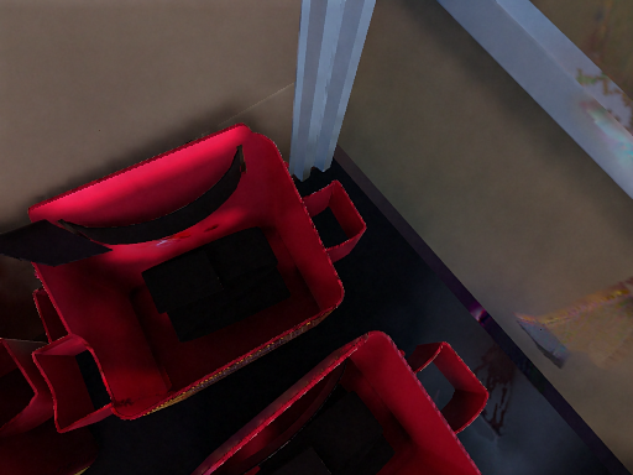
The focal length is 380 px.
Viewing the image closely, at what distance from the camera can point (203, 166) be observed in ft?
0.78

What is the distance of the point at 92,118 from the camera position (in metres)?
0.18

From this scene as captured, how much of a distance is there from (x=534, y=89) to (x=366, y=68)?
0.489 ft

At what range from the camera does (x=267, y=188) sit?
0.30 m

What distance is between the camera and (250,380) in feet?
1.09

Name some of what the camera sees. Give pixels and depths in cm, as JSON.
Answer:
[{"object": "red caddy", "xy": [204, 308], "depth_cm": 28.2}]

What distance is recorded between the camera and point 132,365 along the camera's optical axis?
271mm

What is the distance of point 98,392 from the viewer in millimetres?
318

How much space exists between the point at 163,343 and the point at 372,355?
0.18m

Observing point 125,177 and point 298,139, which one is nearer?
point 125,177

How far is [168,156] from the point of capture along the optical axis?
21.2cm

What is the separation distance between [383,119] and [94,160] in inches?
8.66

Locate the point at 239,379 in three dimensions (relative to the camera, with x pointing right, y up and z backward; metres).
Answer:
(-0.067, -0.122, -0.332)

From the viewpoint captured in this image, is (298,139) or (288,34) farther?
(298,139)

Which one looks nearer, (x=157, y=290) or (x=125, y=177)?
(x=125, y=177)

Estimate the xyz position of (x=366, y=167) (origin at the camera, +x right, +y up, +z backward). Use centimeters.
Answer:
(5.2, 7.2, -39.7)

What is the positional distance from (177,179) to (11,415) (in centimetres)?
18.0

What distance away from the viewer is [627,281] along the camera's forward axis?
8.94 inches
